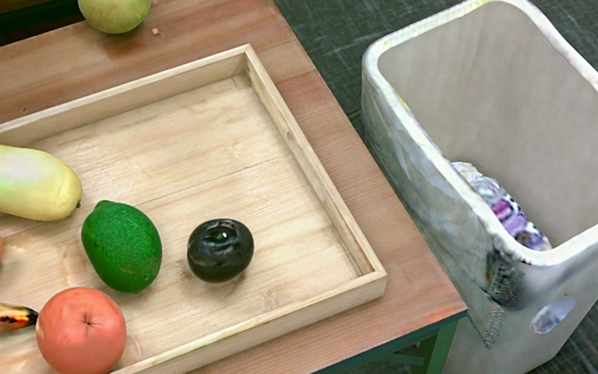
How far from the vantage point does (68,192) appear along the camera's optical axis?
1.372 metres

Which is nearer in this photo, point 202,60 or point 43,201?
point 43,201

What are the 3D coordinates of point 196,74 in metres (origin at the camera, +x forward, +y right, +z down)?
(1.488, -0.099, -0.108)

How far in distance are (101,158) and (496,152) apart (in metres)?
0.610

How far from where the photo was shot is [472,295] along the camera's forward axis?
167.8 centimetres

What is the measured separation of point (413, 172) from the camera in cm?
165.9

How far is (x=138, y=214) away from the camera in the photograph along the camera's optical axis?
1.351 meters

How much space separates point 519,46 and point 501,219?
0.212m

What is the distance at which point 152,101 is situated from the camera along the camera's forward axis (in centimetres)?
148.9

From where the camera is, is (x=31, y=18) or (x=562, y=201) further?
(x=562, y=201)

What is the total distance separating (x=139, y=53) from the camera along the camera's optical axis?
1531 mm

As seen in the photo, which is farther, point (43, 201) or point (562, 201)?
point (562, 201)

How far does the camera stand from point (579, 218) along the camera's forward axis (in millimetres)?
1782

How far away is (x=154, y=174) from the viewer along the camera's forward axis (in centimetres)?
144.5

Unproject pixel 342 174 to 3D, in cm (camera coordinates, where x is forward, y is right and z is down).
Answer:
(146.5, 4.1, -1.2)

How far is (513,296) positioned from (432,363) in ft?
0.587

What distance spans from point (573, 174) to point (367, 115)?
0.253 meters
